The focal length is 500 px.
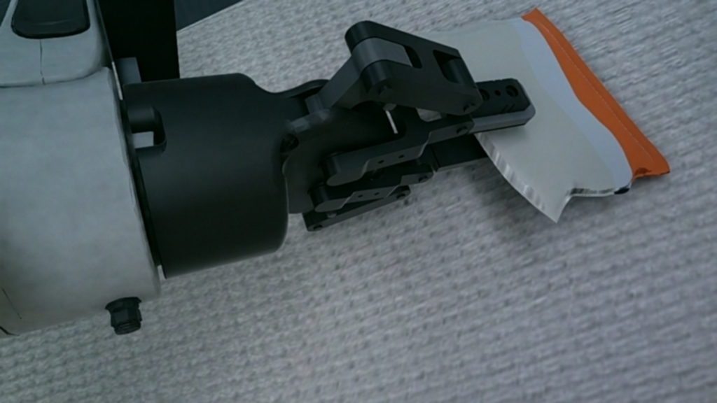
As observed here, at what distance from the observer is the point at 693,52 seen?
0.285m

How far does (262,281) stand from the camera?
304 mm

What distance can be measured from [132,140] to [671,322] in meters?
0.259

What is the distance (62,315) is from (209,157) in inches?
2.75

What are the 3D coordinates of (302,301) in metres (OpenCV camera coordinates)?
(-0.033, 0.059, 0.295)

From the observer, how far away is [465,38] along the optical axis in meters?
0.273

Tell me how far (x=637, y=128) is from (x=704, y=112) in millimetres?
37

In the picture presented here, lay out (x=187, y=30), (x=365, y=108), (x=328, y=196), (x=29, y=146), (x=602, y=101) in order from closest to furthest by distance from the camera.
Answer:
1. (x=29, y=146)
2. (x=365, y=108)
3. (x=328, y=196)
4. (x=602, y=101)
5. (x=187, y=30)

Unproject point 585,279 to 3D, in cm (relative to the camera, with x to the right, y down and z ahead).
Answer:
(12.0, 4.1, 26.5)

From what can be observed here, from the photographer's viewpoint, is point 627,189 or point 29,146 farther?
point 627,189

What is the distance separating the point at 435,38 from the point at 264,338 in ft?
0.642

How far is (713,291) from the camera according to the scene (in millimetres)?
250

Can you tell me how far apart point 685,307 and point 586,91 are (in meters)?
0.123

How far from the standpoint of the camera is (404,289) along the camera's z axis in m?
0.284

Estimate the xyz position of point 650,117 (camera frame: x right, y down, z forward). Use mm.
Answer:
(163, -47, 280)

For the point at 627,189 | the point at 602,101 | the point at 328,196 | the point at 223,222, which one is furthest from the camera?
the point at 602,101

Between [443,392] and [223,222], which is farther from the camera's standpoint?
[443,392]

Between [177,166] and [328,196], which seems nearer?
[177,166]

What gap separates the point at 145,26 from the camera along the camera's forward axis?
19.1 centimetres

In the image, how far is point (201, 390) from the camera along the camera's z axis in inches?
11.55

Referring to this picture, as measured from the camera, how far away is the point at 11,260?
14.1cm

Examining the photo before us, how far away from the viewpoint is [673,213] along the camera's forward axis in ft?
0.867

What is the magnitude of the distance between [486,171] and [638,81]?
100 mm
